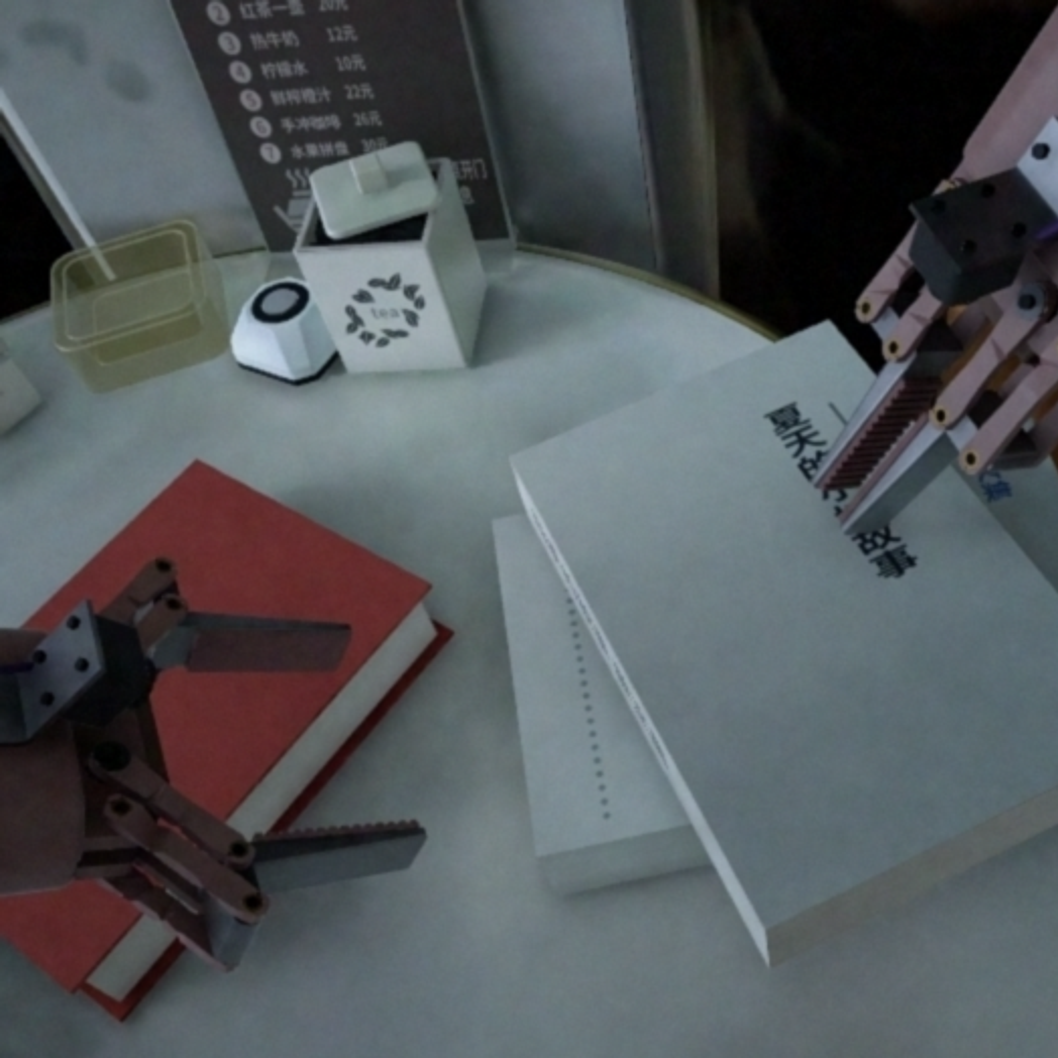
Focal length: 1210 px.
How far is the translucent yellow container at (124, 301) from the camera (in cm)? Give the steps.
Physical size ≈ 9.8 cm
Edges: (52, 333), (221, 281)
Size in the image = √((221 − 52)² + (333 − 281)²) = 177 px
Depth = focal length × physical size ÷ size in the image = 1210 × 9.8 ÷ 177 = 67.0 cm
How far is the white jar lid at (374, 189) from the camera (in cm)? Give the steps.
Physical size ≈ 5.9 cm
Edges: (319, 207), (431, 172)
Size in the image = √((431 − 319)² + (207 − 172)²) = 117 px
Depth = focal length × physical size ÷ size in the image = 1210 × 5.9 ÷ 117 = 61.0 cm
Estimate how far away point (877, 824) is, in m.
0.403
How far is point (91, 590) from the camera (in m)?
0.556
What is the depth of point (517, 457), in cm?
51.2
